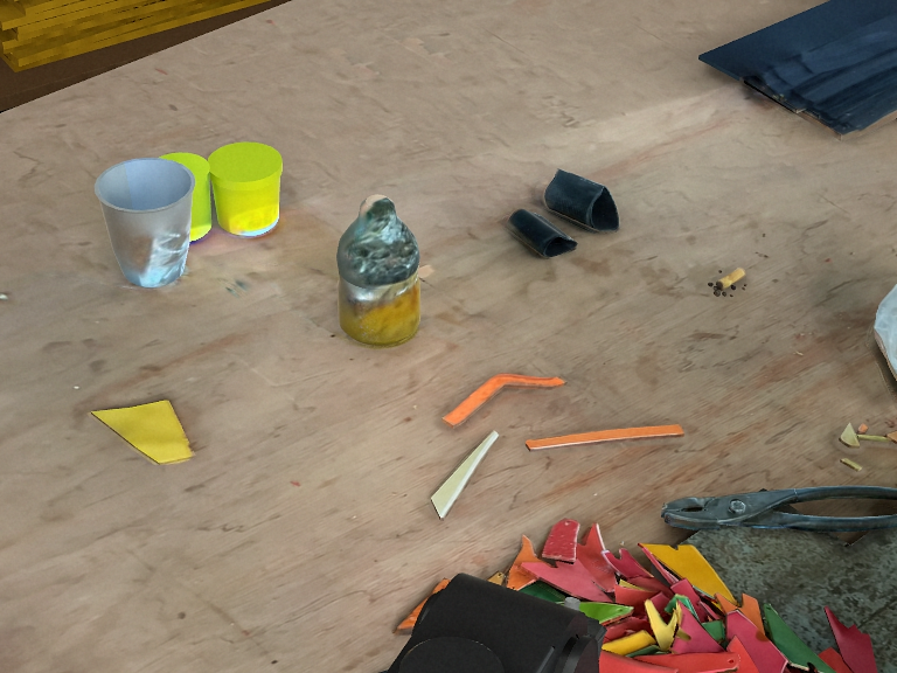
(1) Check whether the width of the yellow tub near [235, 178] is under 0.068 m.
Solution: yes
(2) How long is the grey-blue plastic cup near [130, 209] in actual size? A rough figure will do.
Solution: about 0.1 m
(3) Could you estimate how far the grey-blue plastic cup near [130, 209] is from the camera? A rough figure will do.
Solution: about 1.5 m
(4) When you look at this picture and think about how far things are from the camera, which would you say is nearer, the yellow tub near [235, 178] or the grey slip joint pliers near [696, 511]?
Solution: the grey slip joint pliers
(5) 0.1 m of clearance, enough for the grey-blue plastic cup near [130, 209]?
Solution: yes
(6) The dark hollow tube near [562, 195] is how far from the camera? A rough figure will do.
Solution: about 1.6 m
